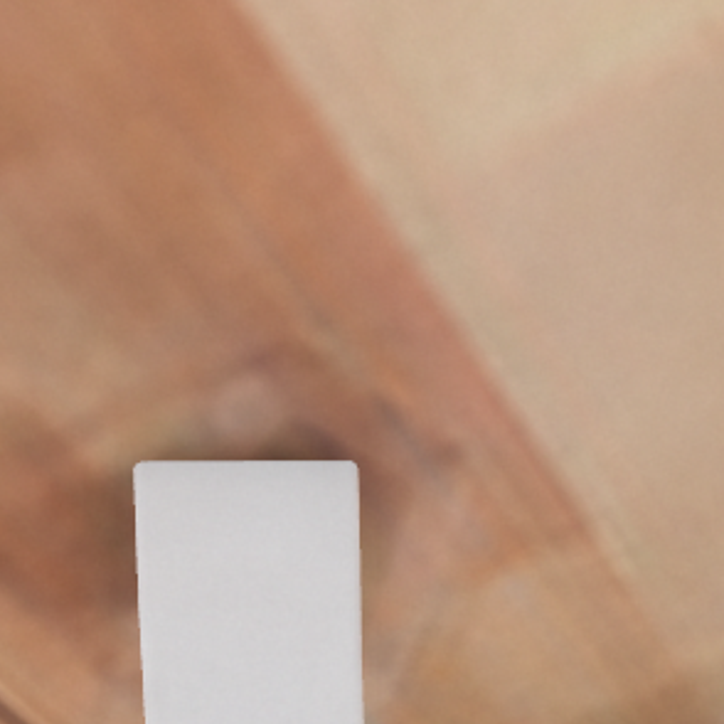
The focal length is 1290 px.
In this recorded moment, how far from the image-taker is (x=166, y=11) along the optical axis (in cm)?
15.8

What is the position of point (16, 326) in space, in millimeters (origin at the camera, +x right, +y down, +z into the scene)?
(-49, -5, 181)

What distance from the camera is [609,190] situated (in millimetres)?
177

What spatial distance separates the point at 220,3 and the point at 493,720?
140mm

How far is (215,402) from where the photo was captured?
0.191 metres

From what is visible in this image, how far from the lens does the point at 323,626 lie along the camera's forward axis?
172 millimetres

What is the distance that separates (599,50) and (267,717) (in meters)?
0.093

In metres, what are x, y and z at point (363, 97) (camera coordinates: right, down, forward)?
(0.000, -0.033, 0.166)

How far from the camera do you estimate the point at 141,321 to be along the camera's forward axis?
0.597 ft

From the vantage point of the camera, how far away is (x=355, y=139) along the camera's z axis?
169 millimetres

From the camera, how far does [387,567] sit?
0.697 ft

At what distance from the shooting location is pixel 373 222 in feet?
0.578

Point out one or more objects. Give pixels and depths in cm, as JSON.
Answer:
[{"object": "white container", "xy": [254, 547], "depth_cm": 18.2}]
